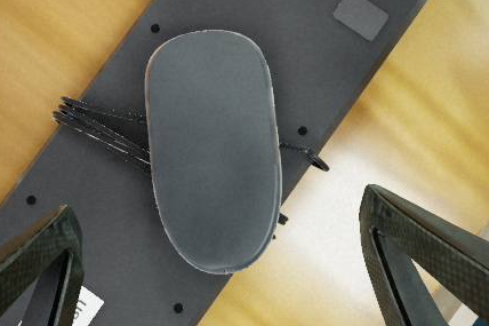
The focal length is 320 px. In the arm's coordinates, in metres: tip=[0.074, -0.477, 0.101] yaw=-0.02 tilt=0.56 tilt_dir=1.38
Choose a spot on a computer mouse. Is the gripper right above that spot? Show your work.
Computer mouse: at (231, 119)
Where the gripper would land: (207, 190)
Offset right in the picture ≈ 0.012 m
Offset up in the picture ≈ 0.030 m
Picture right, in the arm's axes = (cos(yaw), sin(yaw)) = (cos(-0.02), sin(-0.02)) = (1.000, -0.020)
Picture up, in the arm's axes = (-sin(yaw), cos(yaw)) = (0.020, 1.000)
Move = offset right × picture right + offset up × picture up = 0.012 × (1.000, -0.020) + 0.030 × (0.020, 1.000) = (0.013, 0.030) m
New position = tip + move = (0.074, -0.477) + (0.013, 0.030) = (0.087, -0.447) m
Length of the move = √(0.013² + 0.030²) = 0.033 m
Lined up (within 0.02 m)? 0.033 ≥ 0.02, so no
